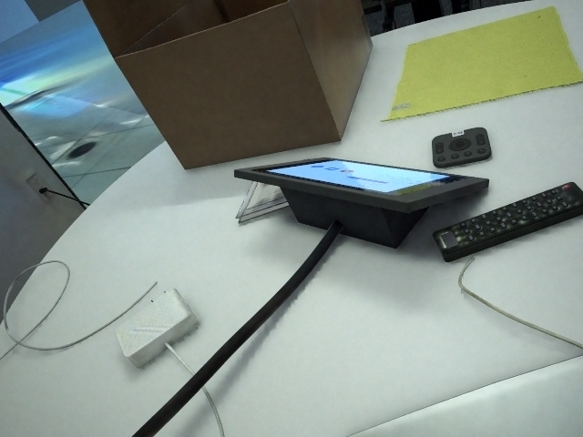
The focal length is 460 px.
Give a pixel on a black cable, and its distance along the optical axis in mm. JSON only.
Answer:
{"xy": [181, 393], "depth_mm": 480}

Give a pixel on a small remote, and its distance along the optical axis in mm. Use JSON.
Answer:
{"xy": [454, 146], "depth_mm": 696}

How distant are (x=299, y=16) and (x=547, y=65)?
444mm

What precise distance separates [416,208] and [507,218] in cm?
13.2

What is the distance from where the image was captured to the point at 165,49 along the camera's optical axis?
2.681ft

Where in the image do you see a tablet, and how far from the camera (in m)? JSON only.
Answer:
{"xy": [376, 210], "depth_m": 0.556}

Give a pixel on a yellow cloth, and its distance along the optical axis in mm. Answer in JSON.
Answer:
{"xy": [455, 67], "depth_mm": 912}

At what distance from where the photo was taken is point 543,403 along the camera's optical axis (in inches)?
14.45

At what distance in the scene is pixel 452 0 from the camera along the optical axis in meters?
2.185

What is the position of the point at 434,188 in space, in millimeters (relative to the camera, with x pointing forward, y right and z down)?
(548, 172, -37)

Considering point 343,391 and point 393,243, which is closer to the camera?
point 343,391

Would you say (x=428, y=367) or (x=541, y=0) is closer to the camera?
(x=428, y=367)

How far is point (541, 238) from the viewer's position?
0.514m

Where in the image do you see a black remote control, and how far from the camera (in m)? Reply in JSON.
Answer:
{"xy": [559, 205], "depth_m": 0.520}

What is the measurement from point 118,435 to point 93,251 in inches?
17.23

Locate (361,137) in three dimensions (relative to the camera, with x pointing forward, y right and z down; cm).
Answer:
(84.5, 12.9, -15.1)

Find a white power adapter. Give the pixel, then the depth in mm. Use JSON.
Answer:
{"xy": [144, 334], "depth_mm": 601}

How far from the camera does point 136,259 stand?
805 millimetres

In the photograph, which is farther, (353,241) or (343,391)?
(353,241)

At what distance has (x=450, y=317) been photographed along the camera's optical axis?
1.578 ft

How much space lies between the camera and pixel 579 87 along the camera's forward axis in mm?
710

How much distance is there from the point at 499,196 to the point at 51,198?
83.22 inches

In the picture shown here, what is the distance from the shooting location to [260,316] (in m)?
0.551
